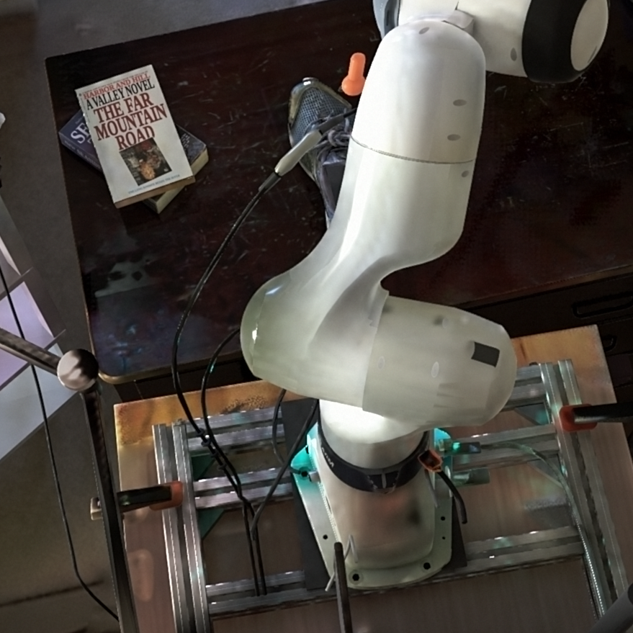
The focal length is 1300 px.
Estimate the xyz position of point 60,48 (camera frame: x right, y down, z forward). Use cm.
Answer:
(-53.5, -55.9, 270.5)

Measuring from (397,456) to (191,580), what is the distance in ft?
0.983

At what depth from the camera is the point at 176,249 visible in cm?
165.4

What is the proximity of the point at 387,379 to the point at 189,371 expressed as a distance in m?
0.541

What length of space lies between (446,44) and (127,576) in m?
0.591

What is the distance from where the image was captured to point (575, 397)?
153.6 cm

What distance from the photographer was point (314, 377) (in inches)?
45.87

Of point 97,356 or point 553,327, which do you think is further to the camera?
point 553,327

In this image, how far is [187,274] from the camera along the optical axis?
1.641m

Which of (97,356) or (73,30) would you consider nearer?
(97,356)

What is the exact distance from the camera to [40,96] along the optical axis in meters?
2.660

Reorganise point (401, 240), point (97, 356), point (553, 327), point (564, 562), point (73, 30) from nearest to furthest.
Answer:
1. point (401, 240)
2. point (564, 562)
3. point (97, 356)
4. point (553, 327)
5. point (73, 30)

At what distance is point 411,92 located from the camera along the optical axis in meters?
1.070

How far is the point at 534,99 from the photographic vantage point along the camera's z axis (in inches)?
67.72

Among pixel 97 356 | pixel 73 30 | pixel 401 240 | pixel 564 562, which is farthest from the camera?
pixel 73 30

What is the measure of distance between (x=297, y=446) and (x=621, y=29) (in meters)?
0.777

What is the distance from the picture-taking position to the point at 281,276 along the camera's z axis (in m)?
1.187

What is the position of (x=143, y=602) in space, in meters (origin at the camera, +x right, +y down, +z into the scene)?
(-0.198, 0.328, 1.494)

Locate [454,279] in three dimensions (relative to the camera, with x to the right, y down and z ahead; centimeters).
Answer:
(17.3, -4.7, 162.5)

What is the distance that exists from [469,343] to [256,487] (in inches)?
18.03

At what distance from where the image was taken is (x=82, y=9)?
274.2cm

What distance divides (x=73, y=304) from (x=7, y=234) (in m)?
0.731
